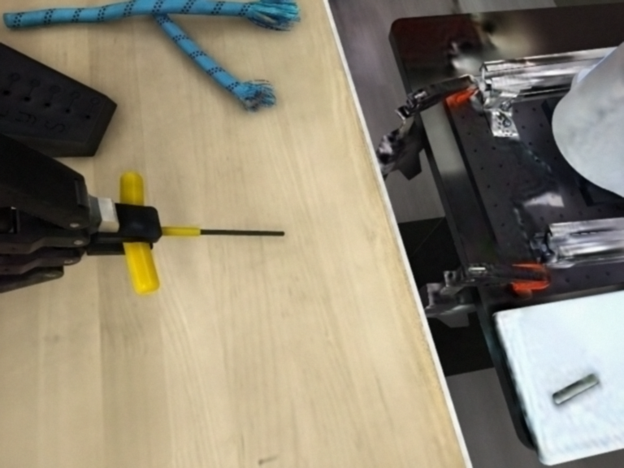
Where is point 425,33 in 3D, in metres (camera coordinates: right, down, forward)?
(0.163, -0.288, 0.643)

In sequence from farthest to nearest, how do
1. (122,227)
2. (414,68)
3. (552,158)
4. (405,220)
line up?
(405,220) → (414,68) → (552,158) → (122,227)

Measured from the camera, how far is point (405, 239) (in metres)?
1.175

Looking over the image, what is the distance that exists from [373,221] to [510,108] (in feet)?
1.102

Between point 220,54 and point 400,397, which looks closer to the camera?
point 400,397

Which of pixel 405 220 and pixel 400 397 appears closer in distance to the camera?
pixel 400 397

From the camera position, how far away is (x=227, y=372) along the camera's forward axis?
0.319 metres

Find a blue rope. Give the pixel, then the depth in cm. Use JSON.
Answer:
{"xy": [267, 7], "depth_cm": 43.2}

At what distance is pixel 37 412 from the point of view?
30.1 cm

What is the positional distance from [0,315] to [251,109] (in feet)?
0.838

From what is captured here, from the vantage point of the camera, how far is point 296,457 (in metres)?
0.301

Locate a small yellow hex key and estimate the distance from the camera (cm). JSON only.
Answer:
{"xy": [145, 278], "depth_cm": 25.4}

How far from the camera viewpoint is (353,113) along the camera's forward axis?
1.360 feet

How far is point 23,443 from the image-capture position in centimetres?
29.3

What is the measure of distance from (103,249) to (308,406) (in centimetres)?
17.2

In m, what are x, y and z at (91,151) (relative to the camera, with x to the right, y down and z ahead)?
(-0.185, -0.069, 0.374)

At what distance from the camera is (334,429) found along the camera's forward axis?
1.014 feet

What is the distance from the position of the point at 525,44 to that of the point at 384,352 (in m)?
0.548

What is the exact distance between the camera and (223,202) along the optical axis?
37.0 centimetres
